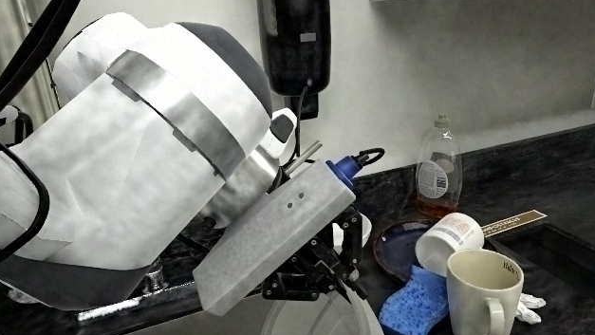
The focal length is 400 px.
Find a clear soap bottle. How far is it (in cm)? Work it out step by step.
Position in the image: (433, 192)
Edges: (438, 128), (438, 218)
Size in pixels = 218 - 128 = 90 px
Real size ≈ 19.8 cm
Depth = focal length × real size / size in pixels = 400 × 19.8 / 90 = 88.0 cm
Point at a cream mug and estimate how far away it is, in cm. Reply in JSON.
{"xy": [474, 271], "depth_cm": 57.6}
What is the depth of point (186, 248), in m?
0.742
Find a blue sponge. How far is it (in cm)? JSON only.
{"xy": [404, 310], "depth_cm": 57.0}
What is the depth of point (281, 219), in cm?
28.5
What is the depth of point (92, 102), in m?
0.207
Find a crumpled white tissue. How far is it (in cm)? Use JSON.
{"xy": [530, 316], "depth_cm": 56.8}
